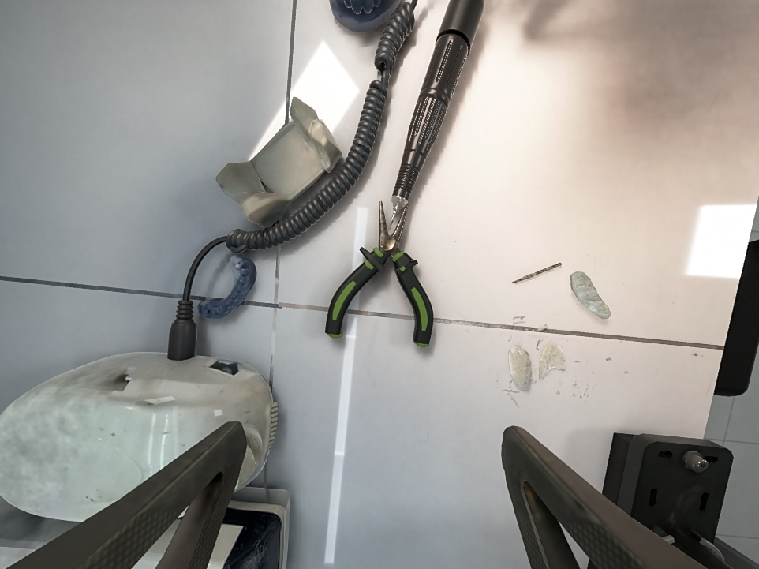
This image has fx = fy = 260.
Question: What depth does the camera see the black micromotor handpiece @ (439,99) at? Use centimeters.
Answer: Approximately 17.5 cm.

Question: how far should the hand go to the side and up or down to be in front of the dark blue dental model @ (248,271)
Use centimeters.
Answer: 9.7 cm to the left, 1.8 cm up.

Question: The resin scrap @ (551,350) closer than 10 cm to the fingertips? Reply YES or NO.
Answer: NO.

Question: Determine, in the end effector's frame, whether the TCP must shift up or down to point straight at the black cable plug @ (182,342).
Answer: Down.

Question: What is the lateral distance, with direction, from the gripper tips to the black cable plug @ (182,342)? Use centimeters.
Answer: 14.0 cm to the left.

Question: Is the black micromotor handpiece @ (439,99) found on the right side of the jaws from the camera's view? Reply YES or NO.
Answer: YES.

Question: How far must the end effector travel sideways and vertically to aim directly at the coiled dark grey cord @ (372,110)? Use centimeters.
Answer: 0.4 cm to the left, 12.6 cm up.

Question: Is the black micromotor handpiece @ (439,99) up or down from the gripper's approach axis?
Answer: Up.

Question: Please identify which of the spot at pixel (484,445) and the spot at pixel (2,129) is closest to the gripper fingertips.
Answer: The spot at pixel (484,445).

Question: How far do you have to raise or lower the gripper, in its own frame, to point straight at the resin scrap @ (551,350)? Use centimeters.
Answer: 4.5 cm down.

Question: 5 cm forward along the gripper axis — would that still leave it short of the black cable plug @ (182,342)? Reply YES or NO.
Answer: YES.

